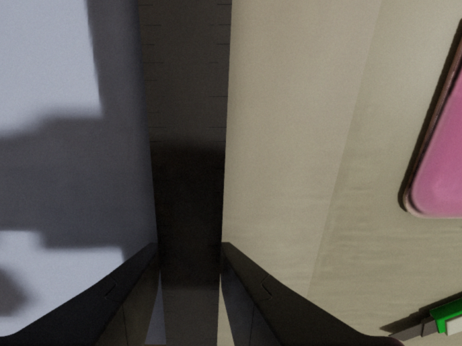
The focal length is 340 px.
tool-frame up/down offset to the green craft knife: 6 centimeters down.
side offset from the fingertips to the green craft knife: 14 centimeters right.
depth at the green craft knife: 19 centimeters.
